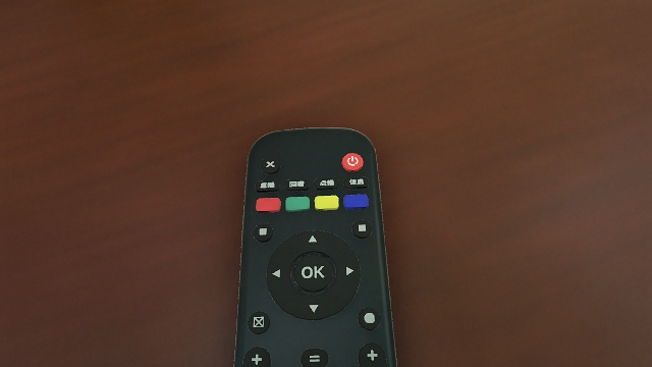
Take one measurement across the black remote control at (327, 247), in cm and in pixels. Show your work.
Real span ~ 4.2 cm
Edge pixels: (241, 247), (386, 247)
Apparent span = 386 - 241 = 145 px
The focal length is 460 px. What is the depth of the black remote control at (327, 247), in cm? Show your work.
Depth = focal length * real span / apparent span = 460 * 4.2 / 145 = 13.3 cm
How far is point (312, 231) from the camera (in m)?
0.13
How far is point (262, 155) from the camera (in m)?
0.15
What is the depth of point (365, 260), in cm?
13.0
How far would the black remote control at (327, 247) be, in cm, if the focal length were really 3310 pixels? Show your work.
Depth = focal length * real span / apparent span = 3310 * 4.2 / 145 = 95.9 cm
